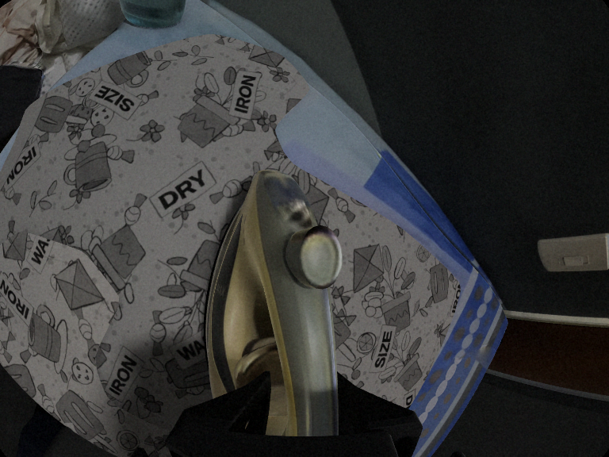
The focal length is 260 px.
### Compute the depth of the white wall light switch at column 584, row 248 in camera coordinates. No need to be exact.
18 cm

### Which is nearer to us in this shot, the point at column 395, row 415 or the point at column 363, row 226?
The point at column 395, row 415

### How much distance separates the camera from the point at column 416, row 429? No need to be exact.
6 cm

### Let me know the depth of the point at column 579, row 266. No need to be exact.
20 cm

